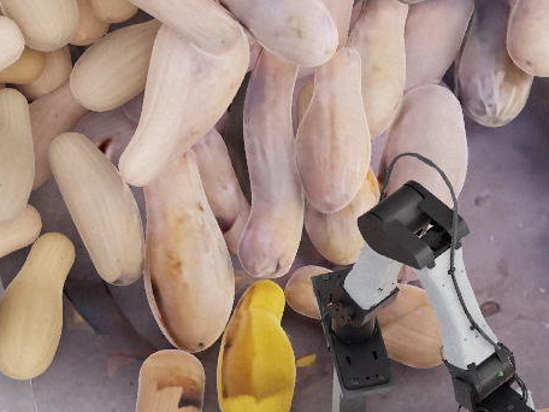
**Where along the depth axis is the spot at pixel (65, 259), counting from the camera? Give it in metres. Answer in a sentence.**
The distance from the camera to the spot at pixel (65, 259) comes out to 4.5m.

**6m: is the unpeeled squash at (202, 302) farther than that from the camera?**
No

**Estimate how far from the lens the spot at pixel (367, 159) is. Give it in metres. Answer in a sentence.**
The spot at pixel (367, 159) is at a depth of 4.5m.

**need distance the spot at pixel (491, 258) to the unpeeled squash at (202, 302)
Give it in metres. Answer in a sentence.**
The Euclidean distance from the spot at pixel (491, 258) to the unpeeled squash at (202, 302) measures 0.5m.

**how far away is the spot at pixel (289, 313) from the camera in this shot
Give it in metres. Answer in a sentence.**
The spot at pixel (289, 313) is at a depth of 4.5m.

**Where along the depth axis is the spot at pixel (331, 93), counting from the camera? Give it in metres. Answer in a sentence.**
The camera sees the spot at pixel (331, 93) at a depth of 4.5m.

